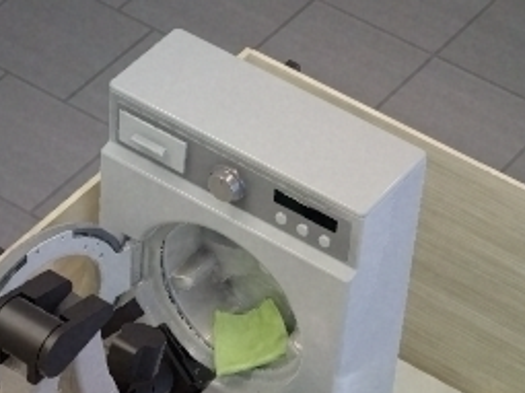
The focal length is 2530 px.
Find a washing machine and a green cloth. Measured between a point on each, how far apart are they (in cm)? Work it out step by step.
Washing machine: pixel (338, 202), depth ≈ 299.0 cm
Green cloth: pixel (241, 346), depth ≈ 333.2 cm
Offset in the image plane ≈ 20.8 cm
Depth offset = 333.2 - 299.0 = 34.2 cm
Distance = sqrt(offset in the image plane^2 + depth offset^2) = sqrt(20.8^2 + 34.2^2) = 40.0 cm
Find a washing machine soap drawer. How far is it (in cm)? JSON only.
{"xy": [157, 147], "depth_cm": 312.1}
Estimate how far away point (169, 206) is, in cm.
316.4
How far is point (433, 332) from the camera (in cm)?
358.8
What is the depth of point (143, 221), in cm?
321.4
